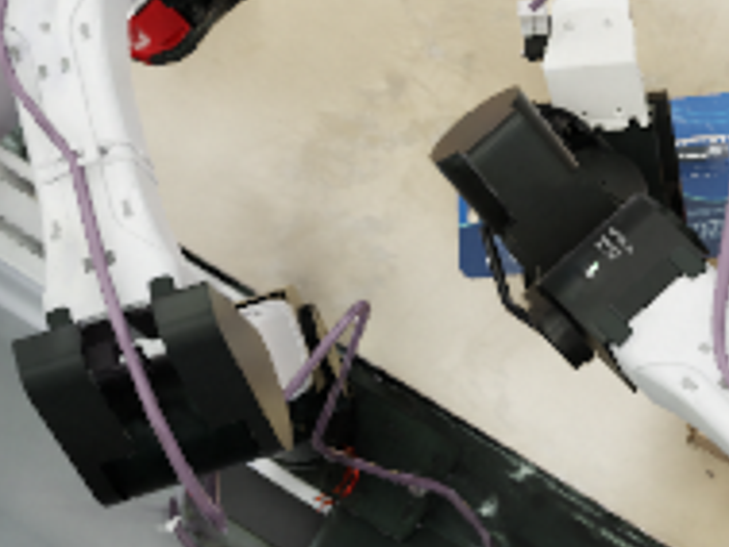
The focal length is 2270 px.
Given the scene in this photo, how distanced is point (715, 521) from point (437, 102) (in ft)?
1.080

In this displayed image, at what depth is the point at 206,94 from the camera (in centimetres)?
152.1

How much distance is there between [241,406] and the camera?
1.039 meters

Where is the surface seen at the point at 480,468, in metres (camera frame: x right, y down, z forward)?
(0.072, 0.122, 1.423)

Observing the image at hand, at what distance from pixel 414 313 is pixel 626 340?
39.6 centimetres

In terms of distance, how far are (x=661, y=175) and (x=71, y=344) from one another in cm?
39.3

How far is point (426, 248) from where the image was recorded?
57.70 inches

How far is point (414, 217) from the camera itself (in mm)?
1472

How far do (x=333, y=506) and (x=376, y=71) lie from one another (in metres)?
0.289

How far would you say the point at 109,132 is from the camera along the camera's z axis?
1.035 metres

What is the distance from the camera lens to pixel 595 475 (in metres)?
1.409

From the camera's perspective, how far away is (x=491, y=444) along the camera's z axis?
1439 millimetres

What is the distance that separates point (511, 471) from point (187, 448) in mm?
402

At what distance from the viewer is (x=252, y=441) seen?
1.058 m

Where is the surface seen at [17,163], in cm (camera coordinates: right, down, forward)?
(-23.1, -7.4, 153.5)

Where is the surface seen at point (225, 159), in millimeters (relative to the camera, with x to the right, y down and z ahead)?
(-91, -75, 1508)

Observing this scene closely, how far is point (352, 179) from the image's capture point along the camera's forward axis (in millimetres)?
1487
